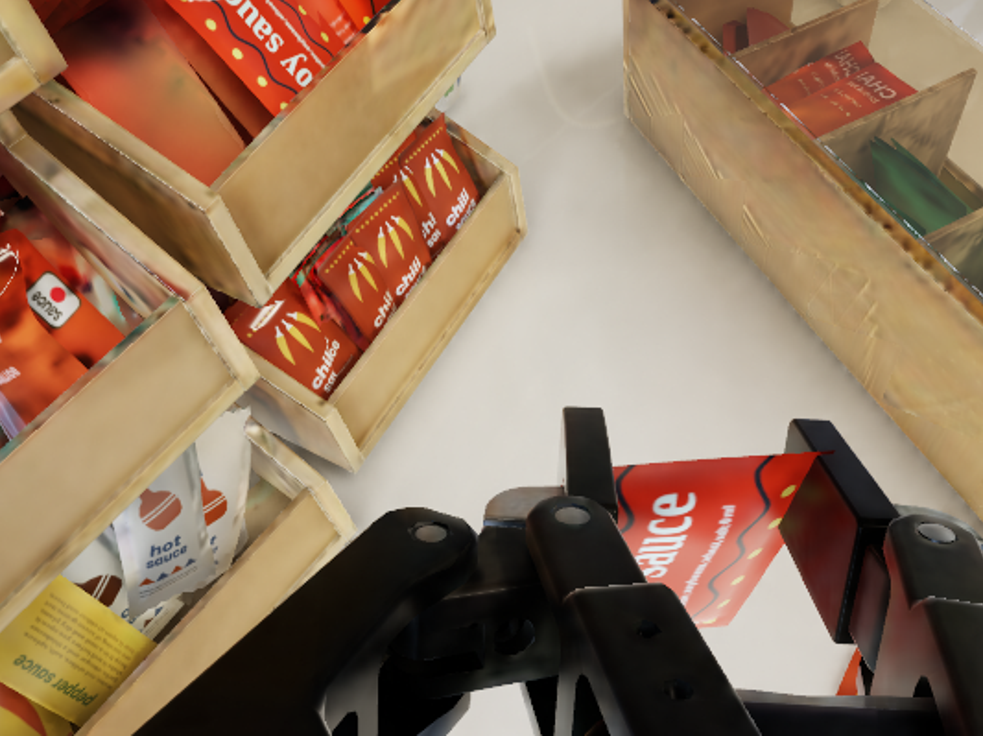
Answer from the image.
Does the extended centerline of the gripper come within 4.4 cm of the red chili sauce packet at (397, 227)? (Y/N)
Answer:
N
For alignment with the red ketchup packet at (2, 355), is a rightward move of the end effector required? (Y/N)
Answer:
N
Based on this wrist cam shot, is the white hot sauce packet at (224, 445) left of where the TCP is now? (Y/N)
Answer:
Y
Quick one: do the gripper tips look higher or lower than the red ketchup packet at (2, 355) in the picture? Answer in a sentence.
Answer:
In the picture, the gripper tips appear lower than the red ketchup packet at (2, 355).
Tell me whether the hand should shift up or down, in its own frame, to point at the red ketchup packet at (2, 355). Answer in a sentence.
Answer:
For pointing at the red ketchup packet at (2, 355), the required vertical shift in the gripper's own frame is down.
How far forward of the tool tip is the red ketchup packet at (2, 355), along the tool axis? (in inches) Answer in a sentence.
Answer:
Counting only the direction the gripper points, the red ketchup packet at (2, 355) is ahead of the jaw tips by 4.2 in.
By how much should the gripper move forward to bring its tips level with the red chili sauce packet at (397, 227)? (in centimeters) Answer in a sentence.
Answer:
The forward offset of the red chili sauce packet at (397, 227) from the gripper's fingertips along the approach axis is 27.2 cm.
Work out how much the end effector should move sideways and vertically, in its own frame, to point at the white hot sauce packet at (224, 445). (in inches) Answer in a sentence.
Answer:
The sideways and vertical offset from the gripper's axis to the white hot sauce packet at (224, 445) is 5.9 in to the left and 3.3 in down.
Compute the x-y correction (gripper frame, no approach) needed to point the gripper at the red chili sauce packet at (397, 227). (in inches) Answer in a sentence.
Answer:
The alignment correction needed for the red chili sauce packet at (397, 227) in the end effector's frame is 3.6 in to the left and 0.7 in down.
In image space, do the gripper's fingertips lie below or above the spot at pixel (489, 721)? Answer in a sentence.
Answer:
In the picture, the gripper's fingertips are above the spot at pixel (489, 721).
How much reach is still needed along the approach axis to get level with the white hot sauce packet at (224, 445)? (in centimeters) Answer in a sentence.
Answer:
Ignoring sideways offset, the white hot sauce packet at (224, 445) is ahead of the fingertips along the gripper's axis by 17.8 cm.
